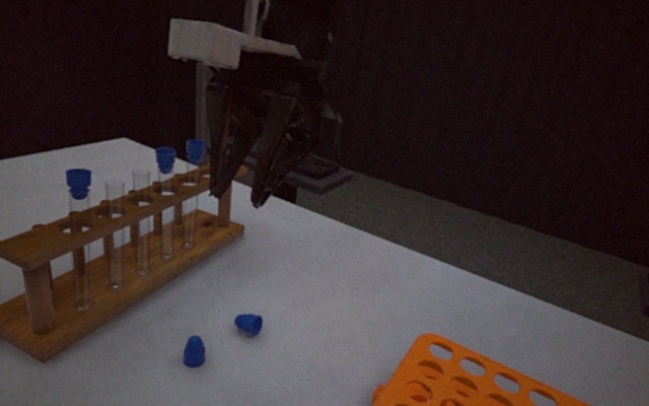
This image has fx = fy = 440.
camera range to the clear test tube located at (192, 216)	42.8 centimetres
distance camera to the spot at (225, 283)	41.7 centimetres
the spot at (225, 283) distance from the clear test tube located at (192, 216)	7.3 centimetres
estimated depth of the spot at (645, 320)	153.8 centimetres
nearer the camera, the spot at (15, 248) or the spot at (134, 31)	the spot at (15, 248)
the spot at (225, 17)/the spot at (513, 13) closer to camera	the spot at (225, 17)
